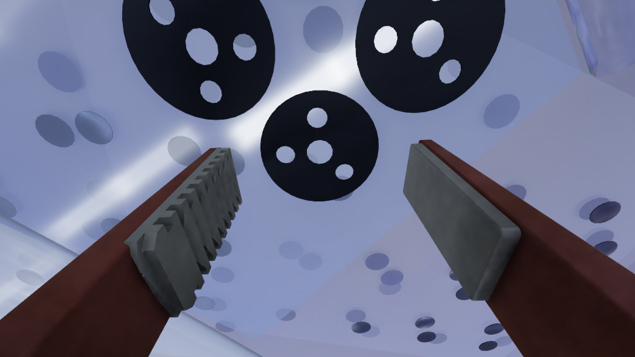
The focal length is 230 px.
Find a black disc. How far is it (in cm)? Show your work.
Position in the image: (304, 151)
Edge pixels: (260, 145), (378, 145)
Span in pixels = 378 - 260 = 118 px
Physical span ≈ 4.6 cm
Distance = focal length * physical span / span in pixels = 230 * 4.6 / 118 = 9.0 cm
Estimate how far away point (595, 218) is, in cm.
11.4
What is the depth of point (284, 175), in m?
0.097
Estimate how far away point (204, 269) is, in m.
0.054
